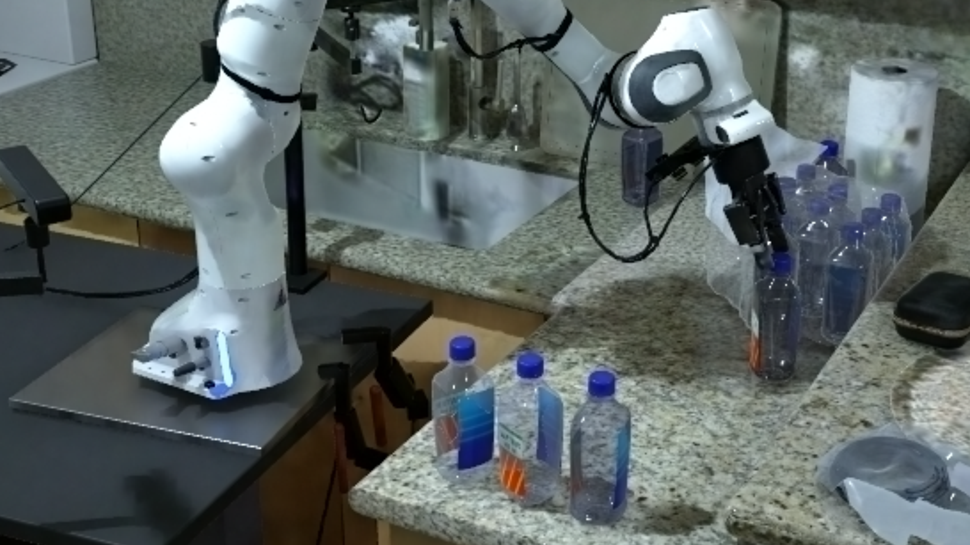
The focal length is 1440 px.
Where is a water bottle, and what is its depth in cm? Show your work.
Location: (608, 434)
Edge pixels: (570, 458), (628, 458)
Apparent size = 628 - 570 = 58 px
True size ≈ 6.7 cm
Depth = focal length × true size / apparent size = 1440 × 6.7 / 58 = 166.3 cm
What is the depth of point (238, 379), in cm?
187.7
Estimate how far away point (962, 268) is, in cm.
205.1
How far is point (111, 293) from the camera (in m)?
2.151
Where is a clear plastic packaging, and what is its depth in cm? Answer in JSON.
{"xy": [901, 490], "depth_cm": 146.3}
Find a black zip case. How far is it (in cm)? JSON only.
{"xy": [960, 313], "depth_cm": 178.6}
